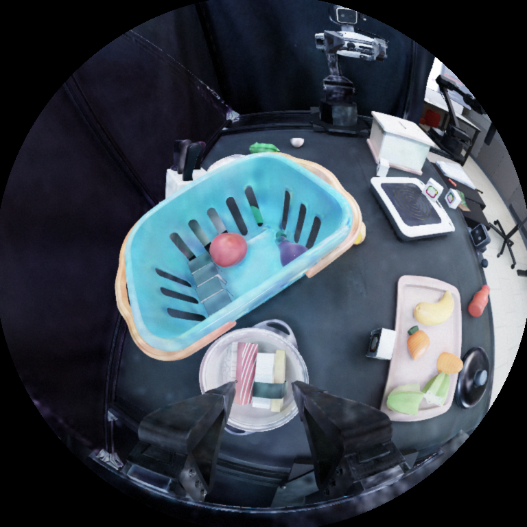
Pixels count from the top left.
Sideways move to line up with the yellow banana toy @ x=426, y=311, please. Tell me briefly.

Just about 22.6 cm right.

Determine the left-right offset of the toy omelette sushi @ x=272, y=385 from the fingertips. Tell me briefly.

Best guess: 0.9 cm right.

How far must the end effector move forward until its tips are level with the toy omelette sushi @ x=272, y=385? Tell me briefly.

Something like 6.1 cm.

Which way, and how far, should the hand shift sideways to be centered on the orange toy carrot @ x=420, y=339? Tell me briefly.

20.5 cm right.

